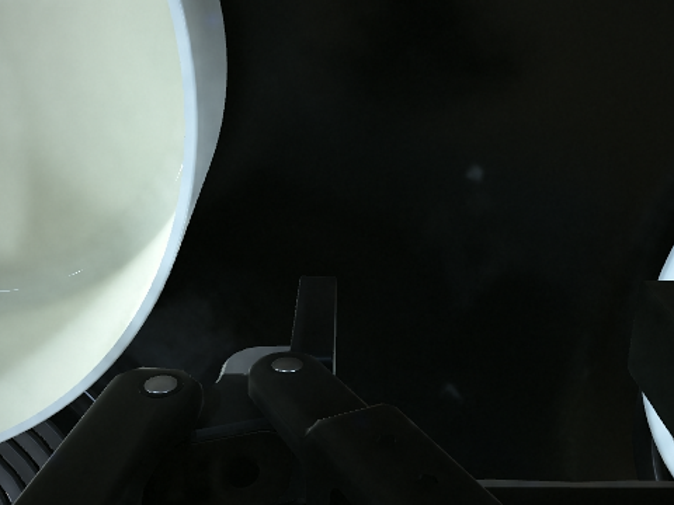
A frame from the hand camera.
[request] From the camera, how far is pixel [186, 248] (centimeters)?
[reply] 35.9 centimeters
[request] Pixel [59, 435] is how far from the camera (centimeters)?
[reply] 38.5 centimeters
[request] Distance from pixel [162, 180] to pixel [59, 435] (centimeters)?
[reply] 14.3 centimeters
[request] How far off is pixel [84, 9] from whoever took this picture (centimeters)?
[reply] 30.8 centimeters
